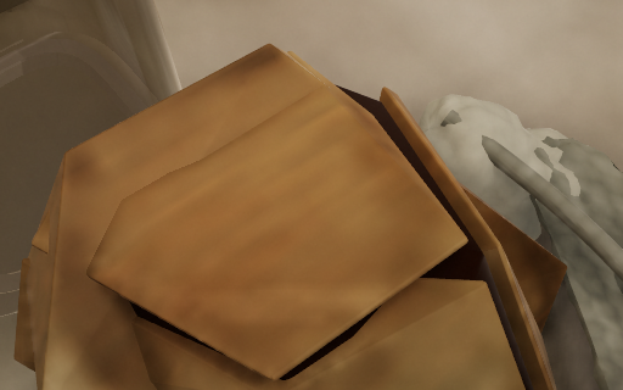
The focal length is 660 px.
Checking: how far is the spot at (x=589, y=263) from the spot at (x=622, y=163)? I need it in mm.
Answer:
36 millimetres
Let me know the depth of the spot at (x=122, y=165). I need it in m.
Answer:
0.071 metres
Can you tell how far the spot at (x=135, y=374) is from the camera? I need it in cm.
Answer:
6.8 centimetres
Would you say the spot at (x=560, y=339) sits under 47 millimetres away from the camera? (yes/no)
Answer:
No
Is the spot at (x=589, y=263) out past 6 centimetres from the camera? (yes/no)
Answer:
Yes
